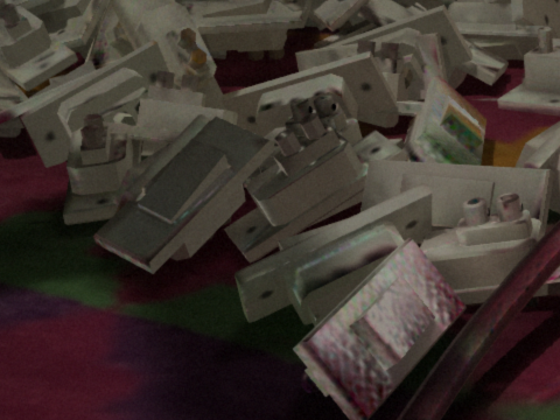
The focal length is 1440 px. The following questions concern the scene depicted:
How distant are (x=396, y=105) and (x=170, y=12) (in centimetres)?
9.8

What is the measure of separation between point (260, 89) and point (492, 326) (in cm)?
18.3

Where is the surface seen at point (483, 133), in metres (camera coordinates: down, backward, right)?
(-0.025, -0.461, 0.065)

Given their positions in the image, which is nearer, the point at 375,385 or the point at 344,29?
the point at 375,385

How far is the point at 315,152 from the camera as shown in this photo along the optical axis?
42.0 centimetres

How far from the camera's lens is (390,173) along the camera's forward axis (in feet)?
1.339

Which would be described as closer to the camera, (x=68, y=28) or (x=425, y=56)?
(x=425, y=56)

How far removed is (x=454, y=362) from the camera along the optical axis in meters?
0.317

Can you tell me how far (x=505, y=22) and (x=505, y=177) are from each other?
0.161m

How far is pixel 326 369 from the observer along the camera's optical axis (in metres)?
0.318

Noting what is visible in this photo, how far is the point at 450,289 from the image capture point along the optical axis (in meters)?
0.359

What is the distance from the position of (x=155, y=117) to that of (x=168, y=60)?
0.053 meters

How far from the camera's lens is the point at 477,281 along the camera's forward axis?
1.203ft

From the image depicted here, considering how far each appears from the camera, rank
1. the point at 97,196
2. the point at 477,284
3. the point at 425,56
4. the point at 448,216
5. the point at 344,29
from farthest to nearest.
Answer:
the point at 344,29 > the point at 425,56 > the point at 97,196 > the point at 448,216 > the point at 477,284

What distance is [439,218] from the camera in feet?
1.290

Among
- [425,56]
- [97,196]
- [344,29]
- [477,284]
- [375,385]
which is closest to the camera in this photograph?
[375,385]

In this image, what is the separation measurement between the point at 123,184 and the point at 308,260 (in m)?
0.091

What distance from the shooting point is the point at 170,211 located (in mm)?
412

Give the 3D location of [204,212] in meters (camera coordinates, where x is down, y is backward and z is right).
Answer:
(0.001, -0.413, -0.022)

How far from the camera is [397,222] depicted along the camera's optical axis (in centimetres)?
37.6

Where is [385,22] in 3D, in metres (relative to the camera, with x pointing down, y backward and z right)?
(-0.068, -0.523, 0.038)

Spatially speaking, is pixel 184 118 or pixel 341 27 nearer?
pixel 184 118

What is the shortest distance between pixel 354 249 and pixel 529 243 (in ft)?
0.146
